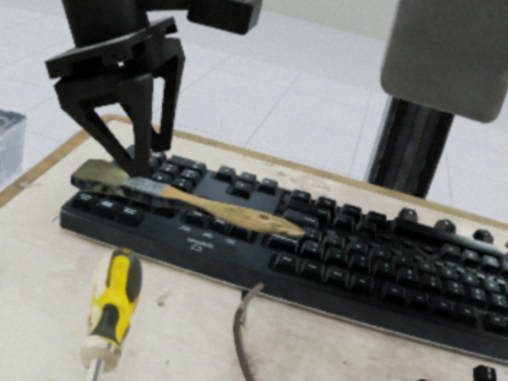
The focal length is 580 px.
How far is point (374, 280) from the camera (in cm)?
42.0
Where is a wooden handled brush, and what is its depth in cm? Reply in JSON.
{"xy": [91, 171], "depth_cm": 46.1}
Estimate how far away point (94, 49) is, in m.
0.36
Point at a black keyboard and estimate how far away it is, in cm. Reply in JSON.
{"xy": [336, 246], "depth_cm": 44.3}
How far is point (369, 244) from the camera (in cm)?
46.0
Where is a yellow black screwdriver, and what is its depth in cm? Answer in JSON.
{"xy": [115, 304], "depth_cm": 33.9}
